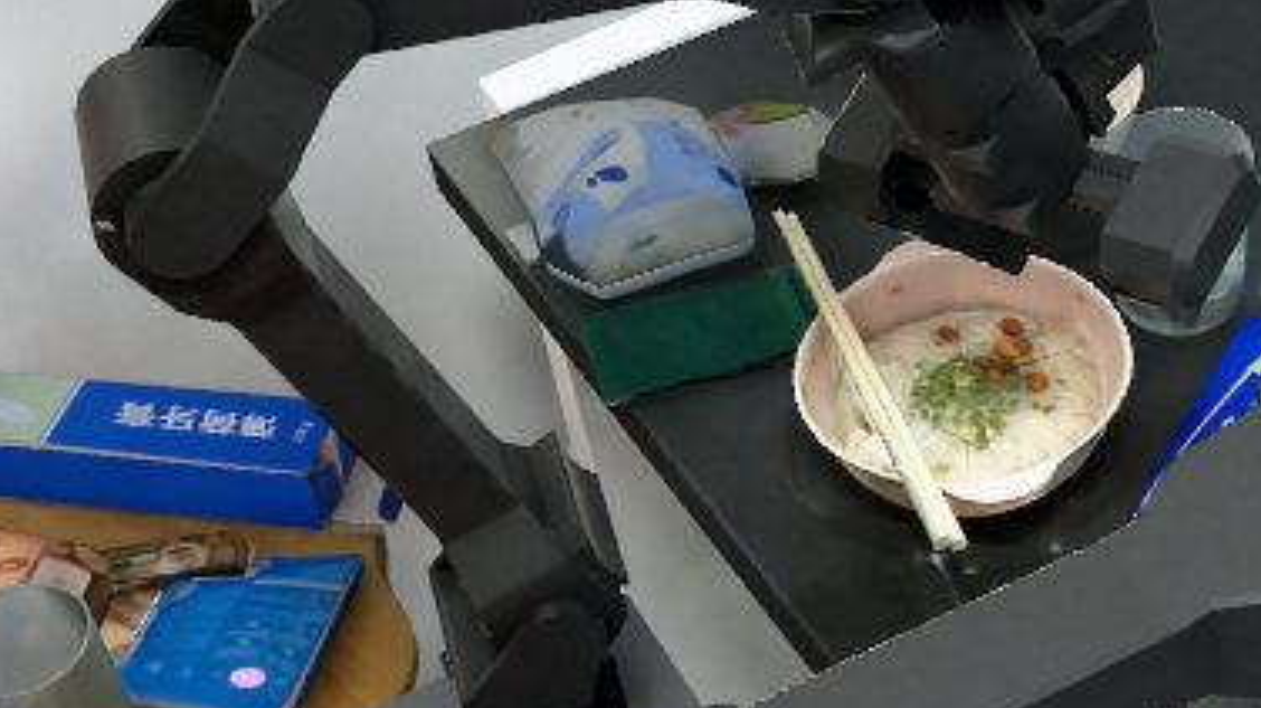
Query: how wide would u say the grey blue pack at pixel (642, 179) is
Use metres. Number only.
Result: 0.10
